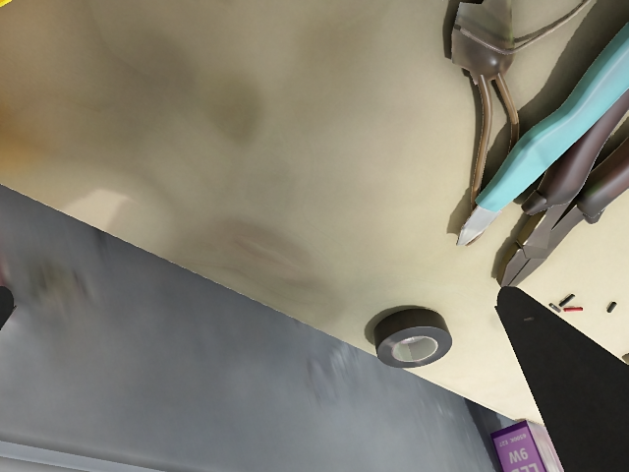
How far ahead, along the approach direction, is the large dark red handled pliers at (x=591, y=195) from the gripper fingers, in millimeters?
124
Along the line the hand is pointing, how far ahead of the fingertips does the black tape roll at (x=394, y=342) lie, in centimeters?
13
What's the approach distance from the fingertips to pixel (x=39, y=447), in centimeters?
3
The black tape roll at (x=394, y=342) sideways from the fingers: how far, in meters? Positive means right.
+0.08
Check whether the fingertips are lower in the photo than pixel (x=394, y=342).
no
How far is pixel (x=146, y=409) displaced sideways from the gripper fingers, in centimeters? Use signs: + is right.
-10
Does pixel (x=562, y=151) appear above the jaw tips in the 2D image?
yes
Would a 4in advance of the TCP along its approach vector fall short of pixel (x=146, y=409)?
no
